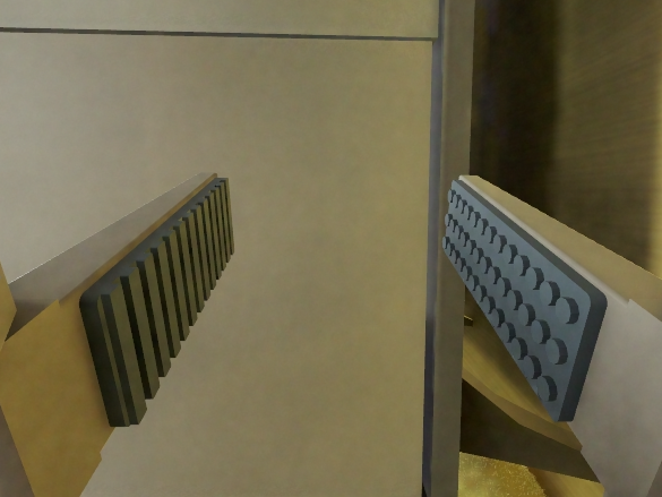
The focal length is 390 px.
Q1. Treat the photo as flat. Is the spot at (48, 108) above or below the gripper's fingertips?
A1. above

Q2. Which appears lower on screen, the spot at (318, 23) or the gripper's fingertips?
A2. the gripper's fingertips

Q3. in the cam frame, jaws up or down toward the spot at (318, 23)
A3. up

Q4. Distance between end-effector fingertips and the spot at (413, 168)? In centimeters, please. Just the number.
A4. 11.2

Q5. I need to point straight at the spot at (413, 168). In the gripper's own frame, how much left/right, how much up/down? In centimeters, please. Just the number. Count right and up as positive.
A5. 4.0, -1.2

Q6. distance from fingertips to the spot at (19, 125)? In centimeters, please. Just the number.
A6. 19.1

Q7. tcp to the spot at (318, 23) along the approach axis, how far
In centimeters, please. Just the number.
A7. 12.4

